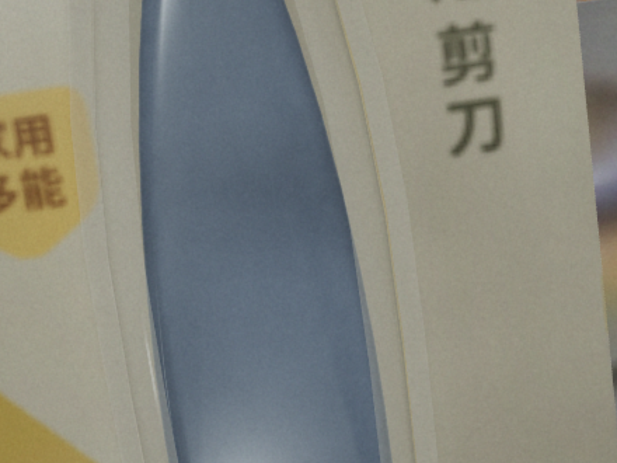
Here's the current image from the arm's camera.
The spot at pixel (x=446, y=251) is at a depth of 152mm.
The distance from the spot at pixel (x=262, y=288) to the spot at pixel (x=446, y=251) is 26mm.
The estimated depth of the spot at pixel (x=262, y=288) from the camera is 144mm.
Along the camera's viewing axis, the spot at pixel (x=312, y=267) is 144mm out.
